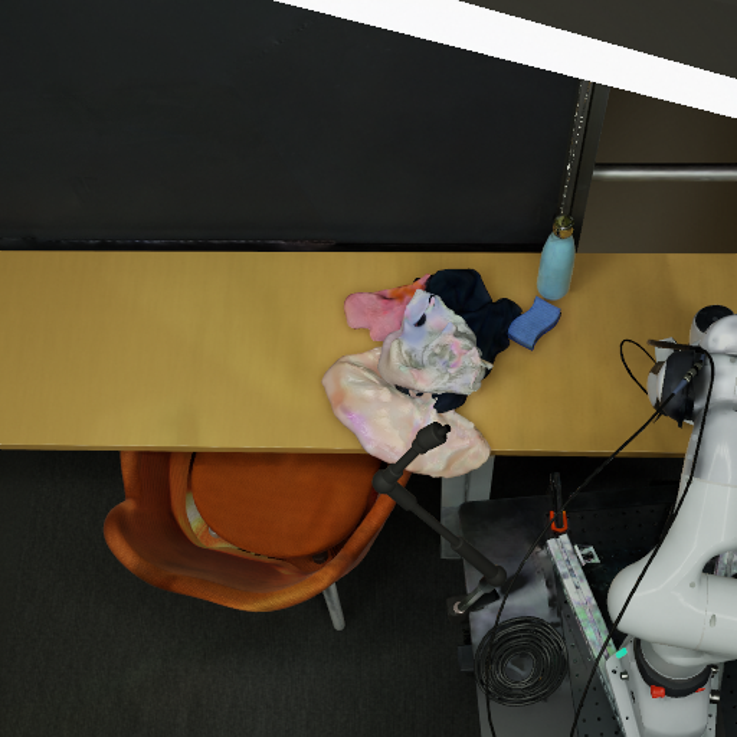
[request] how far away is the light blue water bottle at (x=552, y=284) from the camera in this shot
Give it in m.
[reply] From where the picture was taken, the light blue water bottle at (x=552, y=284) is about 2.6 m away.
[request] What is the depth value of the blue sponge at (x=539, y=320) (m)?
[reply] In this image, the depth of the blue sponge at (x=539, y=320) is roughly 2.6 m.
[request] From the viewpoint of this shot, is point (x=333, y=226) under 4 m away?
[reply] Yes
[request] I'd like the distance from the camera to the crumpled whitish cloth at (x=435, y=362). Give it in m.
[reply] The camera depth at the crumpled whitish cloth at (x=435, y=362) is 2.5 m.
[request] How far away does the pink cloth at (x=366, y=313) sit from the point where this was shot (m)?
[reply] From the viewpoint of this photo, the pink cloth at (x=366, y=313) is 2.7 m away.
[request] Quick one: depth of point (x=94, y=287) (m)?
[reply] From the lens, point (x=94, y=287) is about 2.8 m away.
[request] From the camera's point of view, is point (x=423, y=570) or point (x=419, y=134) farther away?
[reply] In this photo, of point (x=419, y=134) and point (x=423, y=570), the more distant one is point (x=423, y=570).
